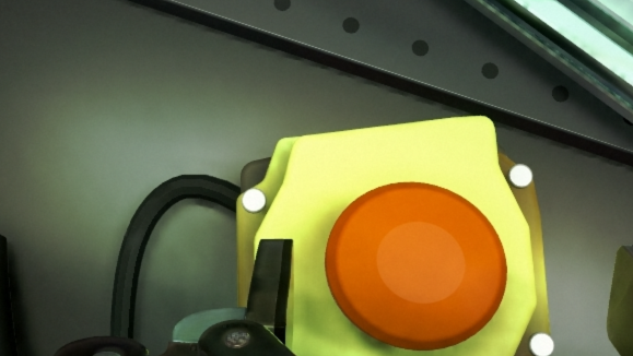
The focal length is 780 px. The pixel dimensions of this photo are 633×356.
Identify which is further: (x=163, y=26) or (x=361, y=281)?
(x=163, y=26)

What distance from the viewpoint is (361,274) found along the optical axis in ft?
0.584

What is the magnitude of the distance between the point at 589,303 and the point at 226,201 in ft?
0.422

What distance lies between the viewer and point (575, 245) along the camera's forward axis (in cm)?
27.4

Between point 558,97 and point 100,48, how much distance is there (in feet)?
0.534

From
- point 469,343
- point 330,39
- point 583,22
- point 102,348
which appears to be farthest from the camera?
point 330,39

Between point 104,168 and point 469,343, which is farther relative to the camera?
point 104,168

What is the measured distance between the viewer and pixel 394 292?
17.7 cm

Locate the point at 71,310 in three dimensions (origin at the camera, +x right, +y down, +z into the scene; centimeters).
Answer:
(-8.2, 4.5, 26.3)

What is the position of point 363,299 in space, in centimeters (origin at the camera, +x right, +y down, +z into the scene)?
(1.1, 2.8, 17.8)

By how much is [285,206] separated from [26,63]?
127 millimetres

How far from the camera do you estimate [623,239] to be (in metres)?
0.275

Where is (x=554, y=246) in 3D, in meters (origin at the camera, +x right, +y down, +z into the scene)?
(0.083, 0.024, 0.274)

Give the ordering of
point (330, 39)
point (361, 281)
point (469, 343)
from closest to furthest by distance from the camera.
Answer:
1. point (361, 281)
2. point (469, 343)
3. point (330, 39)

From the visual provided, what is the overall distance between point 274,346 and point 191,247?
157mm

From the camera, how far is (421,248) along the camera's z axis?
178mm

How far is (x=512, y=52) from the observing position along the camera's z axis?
10.76 inches

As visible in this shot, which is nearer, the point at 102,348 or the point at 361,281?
the point at 102,348

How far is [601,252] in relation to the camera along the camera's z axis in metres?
0.274

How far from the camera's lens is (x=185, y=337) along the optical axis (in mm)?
130

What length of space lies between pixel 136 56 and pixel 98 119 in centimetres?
2.7

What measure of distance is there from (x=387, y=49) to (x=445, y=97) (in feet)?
0.087

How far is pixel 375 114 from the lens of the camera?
28.0cm
